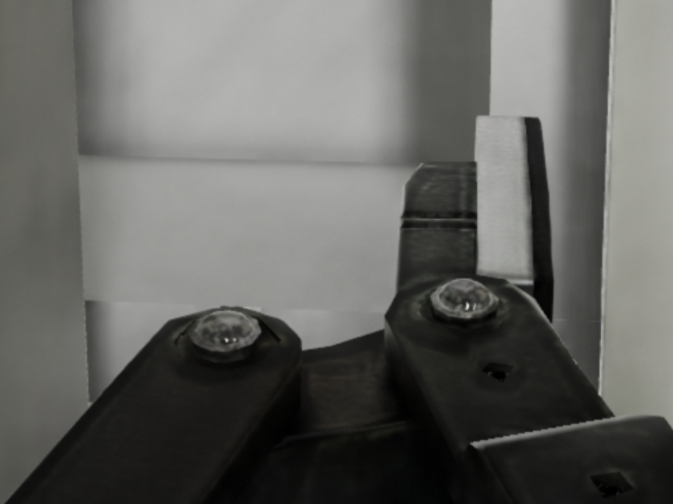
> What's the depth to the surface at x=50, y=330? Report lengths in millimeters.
186 mm.
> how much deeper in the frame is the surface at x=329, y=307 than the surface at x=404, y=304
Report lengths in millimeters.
107 mm.
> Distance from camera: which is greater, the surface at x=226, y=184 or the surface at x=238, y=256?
The surface at x=226, y=184.
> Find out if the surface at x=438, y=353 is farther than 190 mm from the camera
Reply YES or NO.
NO.
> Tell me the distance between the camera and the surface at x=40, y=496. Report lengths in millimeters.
103 mm.
